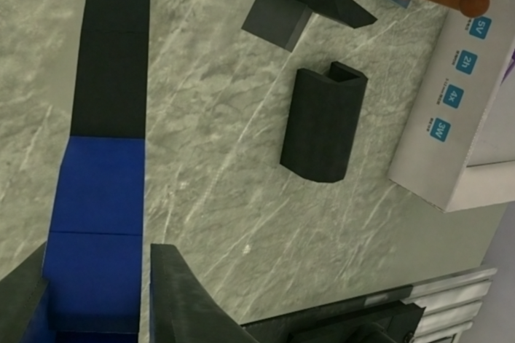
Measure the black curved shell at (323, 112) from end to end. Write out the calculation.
Real span: about 8.8 cm
Endpoints: (308, 179), (335, 61)
Span in the image = sqrt((335 - 308)^2 + (179 - 61)^2) = 121 px
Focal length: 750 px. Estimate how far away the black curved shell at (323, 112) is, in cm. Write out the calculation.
Depth = focal length * real span / span in the image = 750 * 8.8 / 121 = 54.5 cm
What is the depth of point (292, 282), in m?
0.64
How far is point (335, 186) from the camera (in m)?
0.62
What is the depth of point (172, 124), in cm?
47.6
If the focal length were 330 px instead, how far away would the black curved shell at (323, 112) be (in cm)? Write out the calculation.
Depth = focal length * real span / span in the image = 330 * 8.8 / 121 = 24.0 cm
